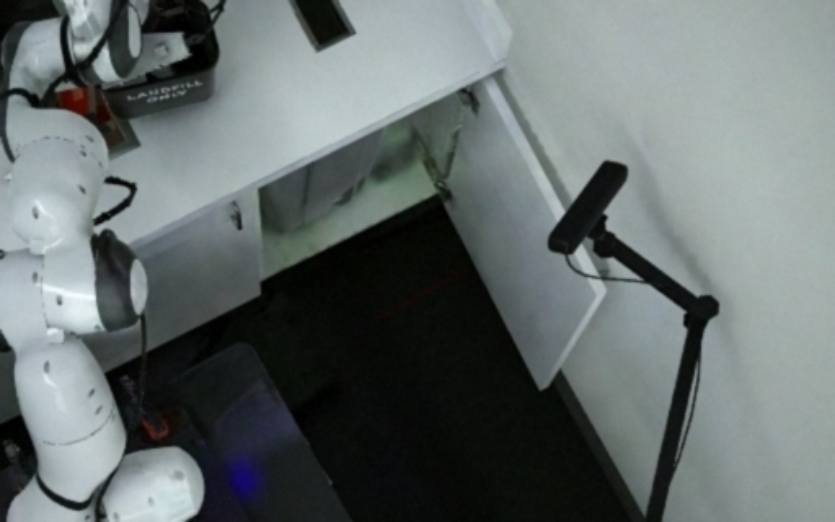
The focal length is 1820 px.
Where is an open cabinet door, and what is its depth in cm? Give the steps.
Location: (498, 222)
Edge pixels: (461, 124), (575, 343)
Apparent size = √((575 − 461)² + (343 − 124)²) = 247 px
Physical size ≈ 42.8 cm
Depth = focal length × physical size ÷ apparent size = 1820 × 42.8 ÷ 247 = 315.4 cm
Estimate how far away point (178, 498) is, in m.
2.33
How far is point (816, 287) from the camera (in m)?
2.13
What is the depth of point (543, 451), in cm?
355.0
